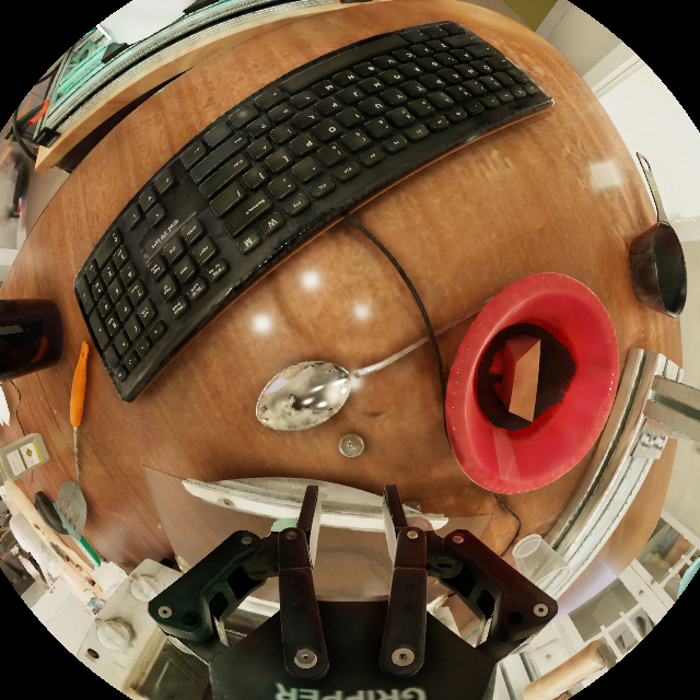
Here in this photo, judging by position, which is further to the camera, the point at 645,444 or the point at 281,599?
the point at 645,444

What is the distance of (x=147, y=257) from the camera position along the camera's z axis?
166 millimetres

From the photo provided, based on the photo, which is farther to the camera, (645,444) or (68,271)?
(68,271)

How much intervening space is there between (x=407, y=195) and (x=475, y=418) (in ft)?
0.524

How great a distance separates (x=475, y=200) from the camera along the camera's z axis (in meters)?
0.172

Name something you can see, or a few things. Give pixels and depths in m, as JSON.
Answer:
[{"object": "silver spoon", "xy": [308, 386], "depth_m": 0.191}, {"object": "black keyboard", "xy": [337, 97], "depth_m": 0.145}, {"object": "red bowl", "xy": [572, 315], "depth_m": 0.149}, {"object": "spatula", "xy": [74, 498], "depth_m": 0.217}]

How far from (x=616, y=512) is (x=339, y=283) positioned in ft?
1.192

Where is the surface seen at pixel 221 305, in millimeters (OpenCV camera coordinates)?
(-83, -29, 169)

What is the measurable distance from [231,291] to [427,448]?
178 millimetres

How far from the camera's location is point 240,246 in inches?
6.23

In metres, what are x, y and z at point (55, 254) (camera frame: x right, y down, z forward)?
(-0.330, -0.107, 0.180)

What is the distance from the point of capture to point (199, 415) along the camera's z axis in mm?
201

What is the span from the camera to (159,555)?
237 mm

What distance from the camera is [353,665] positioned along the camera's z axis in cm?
4.3

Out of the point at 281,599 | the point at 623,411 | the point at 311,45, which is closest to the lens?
the point at 281,599

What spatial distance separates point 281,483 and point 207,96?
0.338 m

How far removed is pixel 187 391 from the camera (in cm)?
19.9

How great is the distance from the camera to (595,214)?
0.168m
